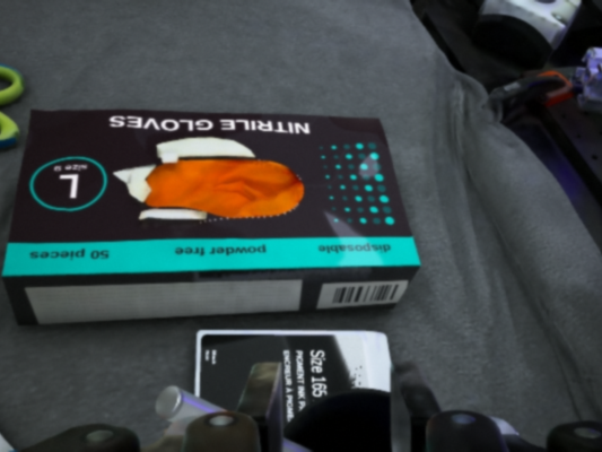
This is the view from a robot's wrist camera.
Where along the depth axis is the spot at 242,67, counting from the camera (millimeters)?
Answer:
Approx. 562 millimeters.
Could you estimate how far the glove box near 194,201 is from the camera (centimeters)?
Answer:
Approx. 39.6 centimeters.
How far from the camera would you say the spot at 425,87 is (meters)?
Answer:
Approx. 0.586 meters.
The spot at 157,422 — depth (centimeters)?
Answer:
Approx. 36.8 centimeters.
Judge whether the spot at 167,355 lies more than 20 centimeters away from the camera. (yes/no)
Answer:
Yes.
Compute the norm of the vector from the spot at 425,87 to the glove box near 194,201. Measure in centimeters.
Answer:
Approx. 28.5 centimeters.
